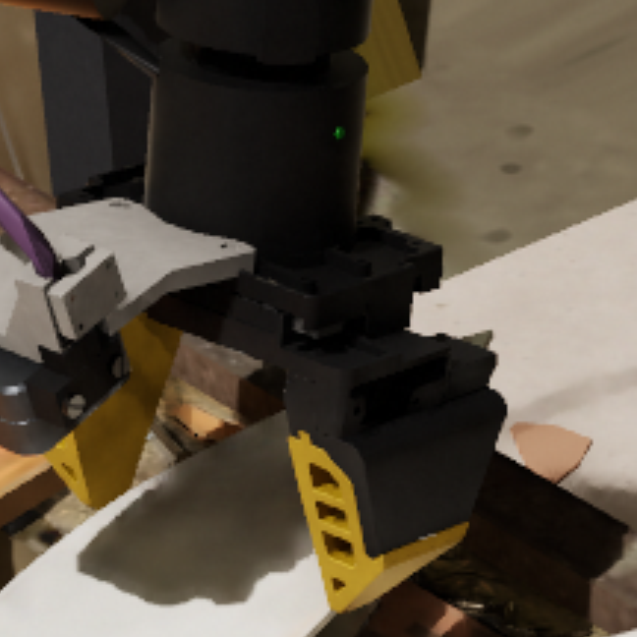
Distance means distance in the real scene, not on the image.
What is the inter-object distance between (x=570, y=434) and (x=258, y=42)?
470 millimetres

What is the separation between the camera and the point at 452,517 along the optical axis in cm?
123.8

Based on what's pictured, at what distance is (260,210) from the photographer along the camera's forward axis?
3.996 feet

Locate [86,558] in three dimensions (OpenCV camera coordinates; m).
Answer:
(-0.064, 0.067, 1.288)

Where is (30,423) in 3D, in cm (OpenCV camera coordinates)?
(-7.3, 2.7, 118.8)

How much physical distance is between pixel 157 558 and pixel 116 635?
0.033 meters

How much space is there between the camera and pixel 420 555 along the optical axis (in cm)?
123.2

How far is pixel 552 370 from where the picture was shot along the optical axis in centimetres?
168.1

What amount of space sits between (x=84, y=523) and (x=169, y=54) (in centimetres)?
14.8

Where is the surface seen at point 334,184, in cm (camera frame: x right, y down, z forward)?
(0.4, -3.5, 122.6)

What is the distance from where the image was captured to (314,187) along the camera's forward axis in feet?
4.005

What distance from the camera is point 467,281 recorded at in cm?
172.8

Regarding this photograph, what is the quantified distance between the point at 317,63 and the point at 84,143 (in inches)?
19.33

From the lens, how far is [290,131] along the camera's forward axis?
121.2cm

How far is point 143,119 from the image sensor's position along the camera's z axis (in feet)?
5.562

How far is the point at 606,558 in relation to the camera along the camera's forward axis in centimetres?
130.9
